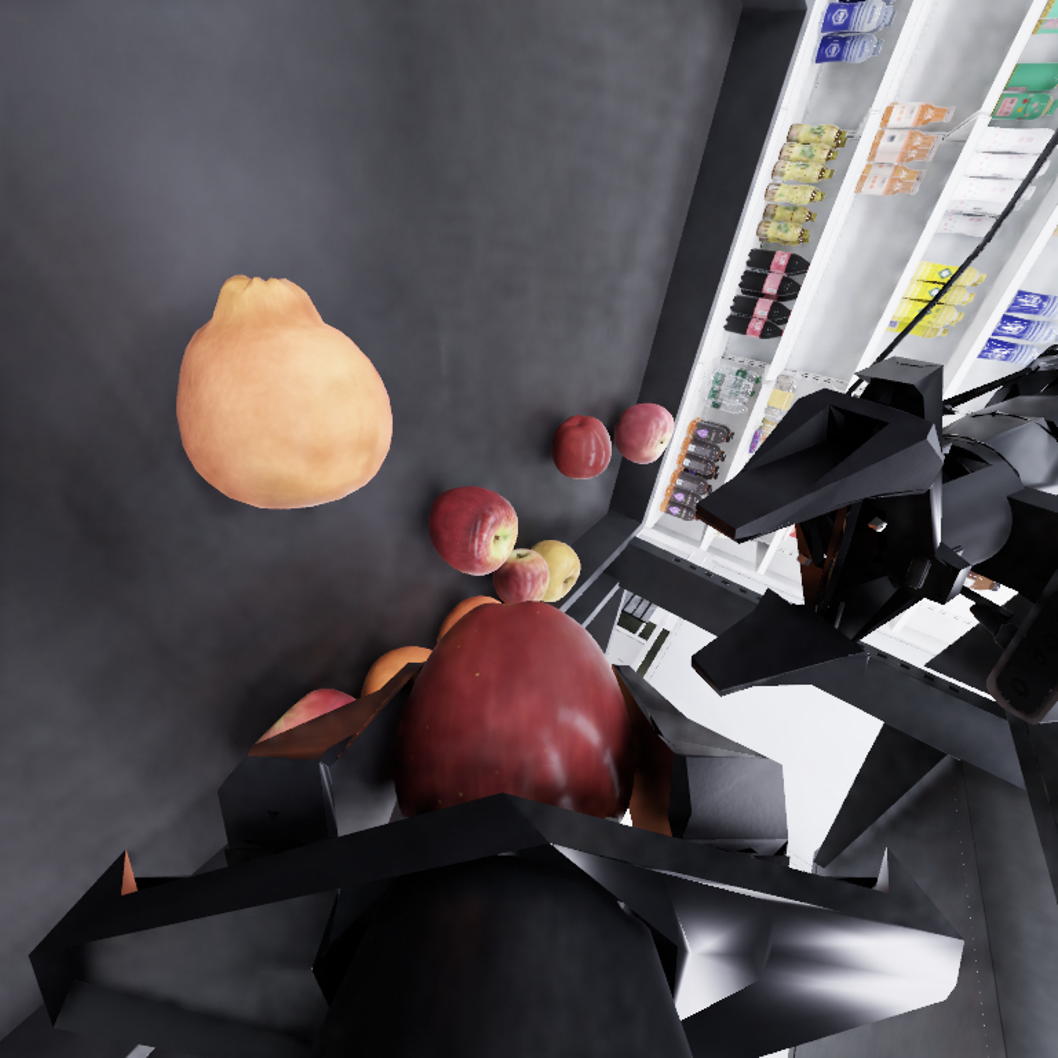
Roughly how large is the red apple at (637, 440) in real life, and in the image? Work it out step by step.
Physical span ≈ 9.2 cm
Endpoints: (628, 459), (656, 405)
Span in pixels = √((656 - 628)² + (459 - 405)²) = 61 px
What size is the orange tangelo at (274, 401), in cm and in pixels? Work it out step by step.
Physical span ≈ 8.8 cm
Endpoints: (199, 474), (345, 335)
Span in pixels = √((345 - 199)² + (474 - 335)²) = 202 px
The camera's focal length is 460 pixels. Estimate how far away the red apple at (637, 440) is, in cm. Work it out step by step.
Depth = focal length × physical span / span in pixels = 460 × 9.2 / 61 = 69.4 cm
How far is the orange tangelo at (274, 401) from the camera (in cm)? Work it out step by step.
Depth = focal length × physical span / span in pixels = 460 × 8.8 / 202 = 20.0 cm
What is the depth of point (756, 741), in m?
1.368
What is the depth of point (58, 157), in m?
0.165
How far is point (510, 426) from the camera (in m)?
0.488
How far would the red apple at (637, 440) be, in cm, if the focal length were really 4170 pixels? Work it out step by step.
Depth = focal length × physical span / span in pixels = 4170 × 9.2 / 61 = 628.9 cm
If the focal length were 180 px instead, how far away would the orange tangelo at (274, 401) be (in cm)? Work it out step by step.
Depth = focal length × physical span / span in pixels = 180 × 8.8 / 202 = 7.8 cm
